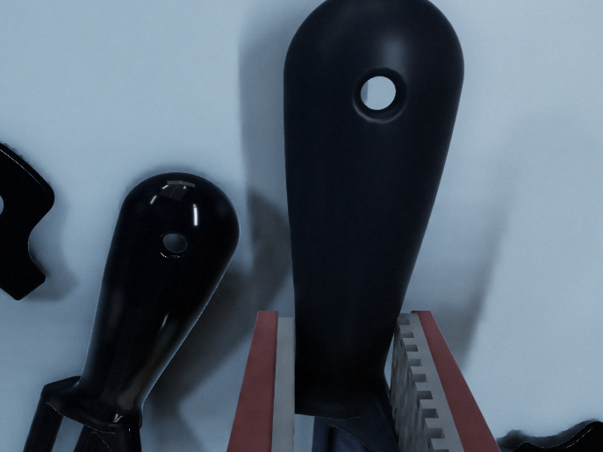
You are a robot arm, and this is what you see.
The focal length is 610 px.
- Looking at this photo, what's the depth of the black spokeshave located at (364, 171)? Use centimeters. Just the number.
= 9.0
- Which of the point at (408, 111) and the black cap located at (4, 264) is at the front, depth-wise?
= point at (408, 111)
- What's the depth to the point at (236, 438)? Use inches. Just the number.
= 3.3
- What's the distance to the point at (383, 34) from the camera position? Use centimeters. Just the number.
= 8.1
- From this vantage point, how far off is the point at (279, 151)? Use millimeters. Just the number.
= 133
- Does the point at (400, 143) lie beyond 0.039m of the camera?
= yes
